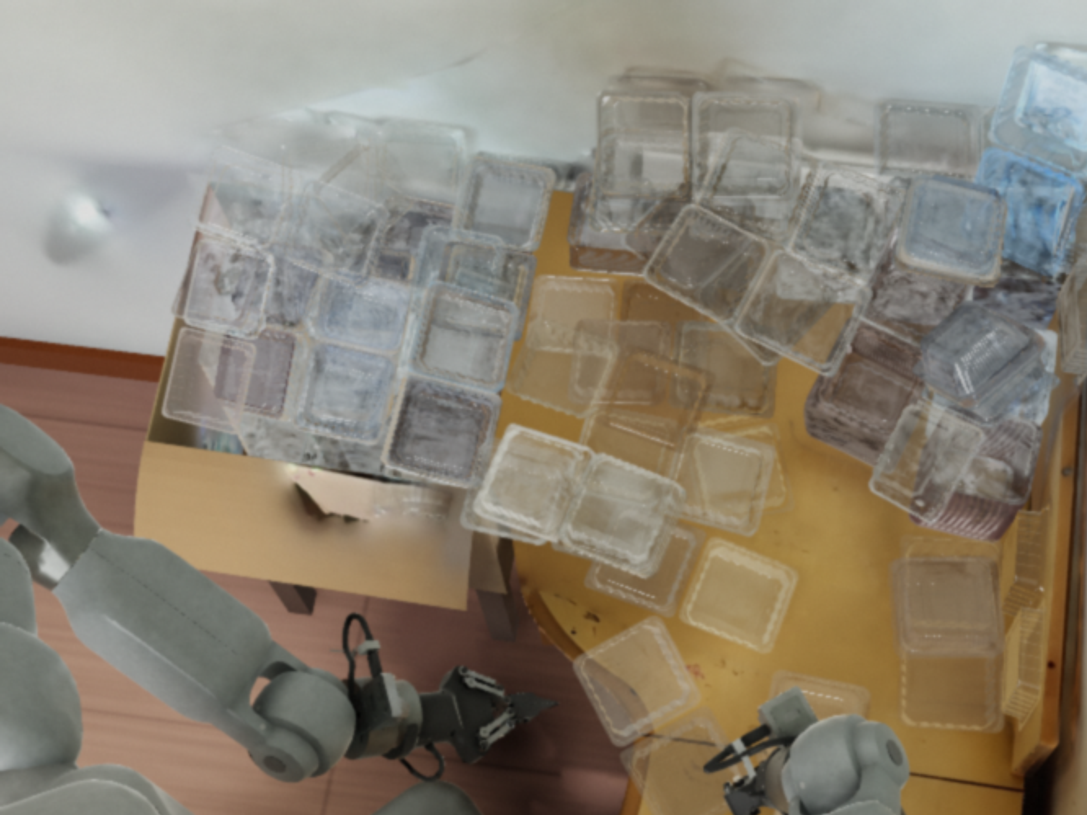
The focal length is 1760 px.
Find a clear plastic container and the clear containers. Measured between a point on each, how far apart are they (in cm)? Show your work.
Clear plastic container: pixel (624, 701), depth: about 181.9 cm
Clear containers: pixel (745, 273), depth: about 183.9 cm
Gap across the image: about 46.1 cm
Depth gap = 183.9 - 181.9 = 2.0 cm
Distance = sqrt(gap across the image^2 + depth gap^2) = sqrt(46.1^2 + 2.0^2) = 46.1 cm
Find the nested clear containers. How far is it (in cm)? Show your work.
Position in the image: (583, 480)
Opposite edges: (491, 465), (673, 534)
Size in pixels = sqrt((673 - 491)^2 + (534 - 465)^2) = 195 px
True size: about 20.7 cm
Distance from the camera = focal length * true size / size in pixels = 1760 * 20.7 / 195 = 186.8 cm
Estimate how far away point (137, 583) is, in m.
1.525
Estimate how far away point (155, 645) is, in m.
1.514
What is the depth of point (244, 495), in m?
1.979
